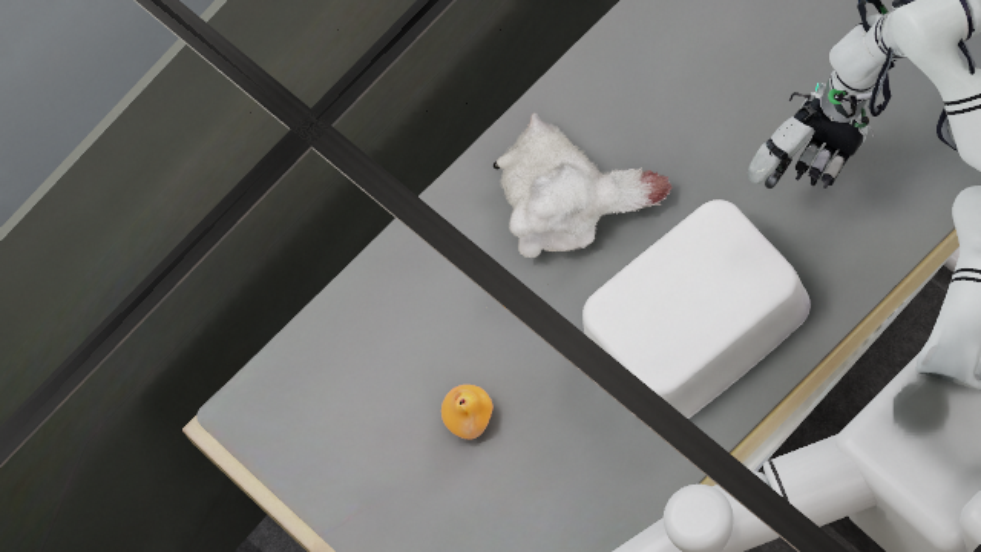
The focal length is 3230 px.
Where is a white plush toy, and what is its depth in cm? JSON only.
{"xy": [544, 174], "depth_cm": 441.5}
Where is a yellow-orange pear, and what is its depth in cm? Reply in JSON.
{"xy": [465, 402], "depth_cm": 435.2}
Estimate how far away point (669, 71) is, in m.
4.589
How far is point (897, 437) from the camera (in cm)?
383.8
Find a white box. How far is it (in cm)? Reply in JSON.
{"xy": [741, 299], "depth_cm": 433.6}
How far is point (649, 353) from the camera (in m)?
4.329
